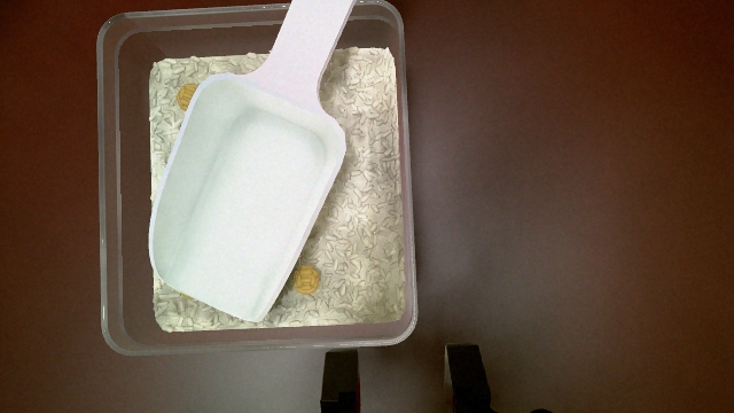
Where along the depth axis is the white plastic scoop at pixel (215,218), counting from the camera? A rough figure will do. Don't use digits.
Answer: ten inches
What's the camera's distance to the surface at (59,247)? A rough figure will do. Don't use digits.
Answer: fourteen inches
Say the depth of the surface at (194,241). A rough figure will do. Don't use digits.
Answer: ten inches
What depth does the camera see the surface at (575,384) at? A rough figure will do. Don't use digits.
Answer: thirteen inches
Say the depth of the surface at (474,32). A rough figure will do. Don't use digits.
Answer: fourteen inches
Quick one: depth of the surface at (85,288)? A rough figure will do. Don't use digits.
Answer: fourteen inches
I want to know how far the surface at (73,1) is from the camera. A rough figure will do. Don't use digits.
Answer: fourteen inches
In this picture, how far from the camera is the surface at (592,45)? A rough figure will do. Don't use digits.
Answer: fourteen inches
